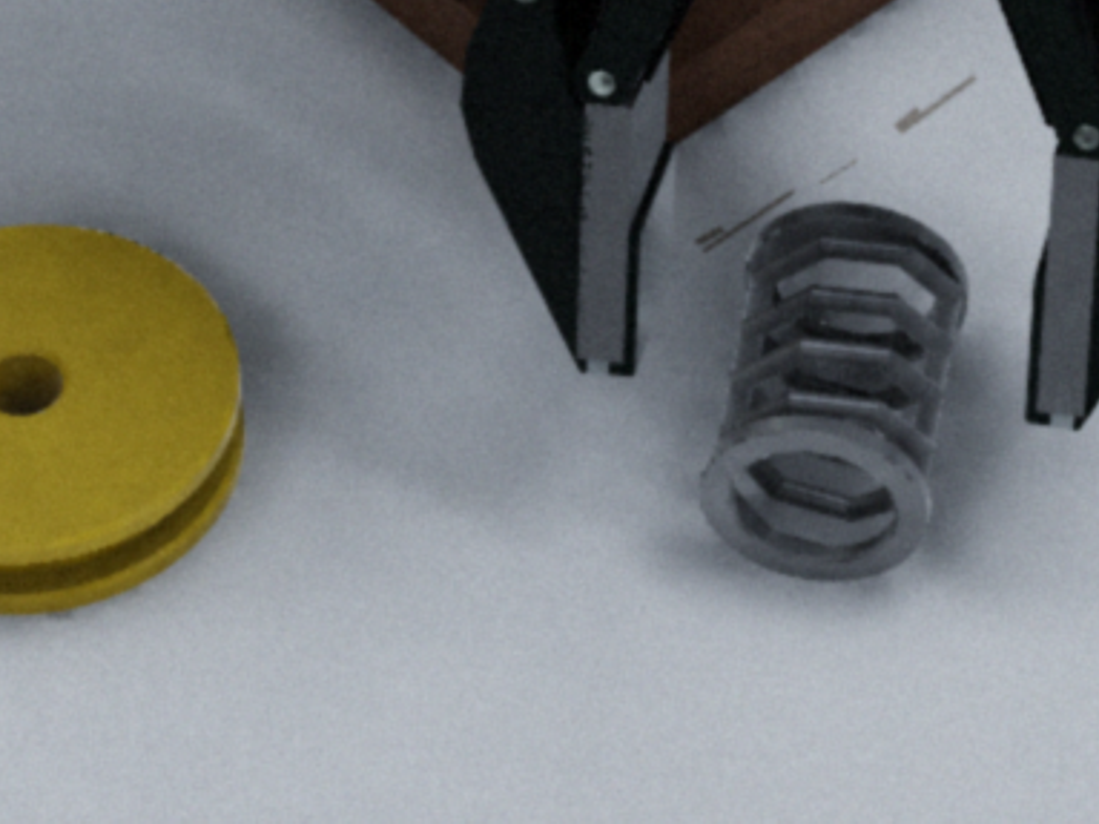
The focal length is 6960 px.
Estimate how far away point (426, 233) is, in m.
0.936
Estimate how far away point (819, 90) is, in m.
0.955
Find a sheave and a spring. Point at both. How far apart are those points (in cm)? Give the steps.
Sheave: at (67, 434), depth ≈ 89.2 cm
Spring: at (776, 429), depth ≈ 87.4 cm
Offset in the image plane ≈ 9.1 cm
Depth offset = 89.2 - 87.4 = 1.8 cm
Straight-line distance = √(offset in the image plane² + depth offset²) = √(9.1² + 1.8²) = 9.3 cm
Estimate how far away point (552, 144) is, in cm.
86.7
